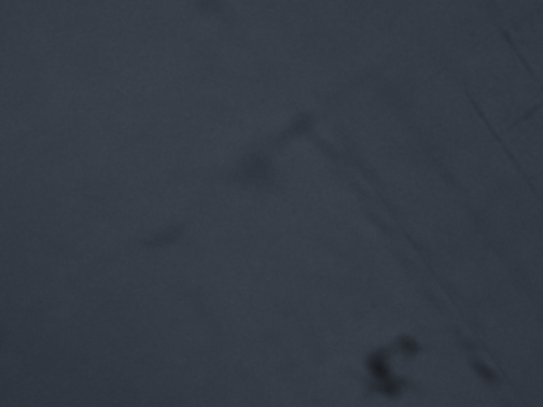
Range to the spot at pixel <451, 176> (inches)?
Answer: 12
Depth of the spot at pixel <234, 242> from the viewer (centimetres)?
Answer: 33
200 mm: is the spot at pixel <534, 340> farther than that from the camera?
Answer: Yes.
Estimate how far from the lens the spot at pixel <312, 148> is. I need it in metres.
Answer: 0.32
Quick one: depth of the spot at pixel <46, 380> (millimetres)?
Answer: 336
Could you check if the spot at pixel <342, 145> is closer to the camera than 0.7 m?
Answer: Yes.
